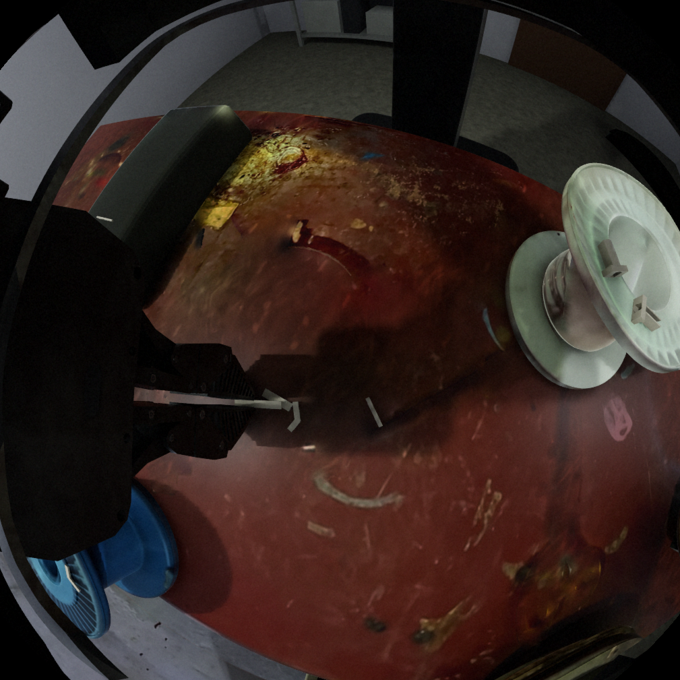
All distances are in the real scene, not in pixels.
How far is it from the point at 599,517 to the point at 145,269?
44.6cm

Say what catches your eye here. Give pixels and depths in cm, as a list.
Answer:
- small t-shaped plastic bracket [640,316]: 9.5 cm
- black box [200,137]: 20.9 cm

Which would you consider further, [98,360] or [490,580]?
[490,580]

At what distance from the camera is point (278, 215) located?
0.238m

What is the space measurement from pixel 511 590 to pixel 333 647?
151 millimetres

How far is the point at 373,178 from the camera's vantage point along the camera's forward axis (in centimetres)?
23.9

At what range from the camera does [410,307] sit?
209 millimetres

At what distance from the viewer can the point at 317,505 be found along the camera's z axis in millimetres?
185

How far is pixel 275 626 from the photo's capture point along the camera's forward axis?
16.1cm

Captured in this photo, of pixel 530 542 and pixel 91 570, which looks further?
pixel 530 542

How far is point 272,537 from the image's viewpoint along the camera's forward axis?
182 millimetres

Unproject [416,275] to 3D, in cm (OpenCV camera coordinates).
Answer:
(5.7, -4.7, 21.4)

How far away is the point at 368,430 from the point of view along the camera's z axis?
193mm

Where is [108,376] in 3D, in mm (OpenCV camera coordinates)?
(-59, 9, 60)

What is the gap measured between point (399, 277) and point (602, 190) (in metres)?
0.162

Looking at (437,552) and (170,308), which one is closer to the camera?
(437,552)

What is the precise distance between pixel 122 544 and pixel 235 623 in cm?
11.6

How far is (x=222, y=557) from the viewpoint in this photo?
180 millimetres
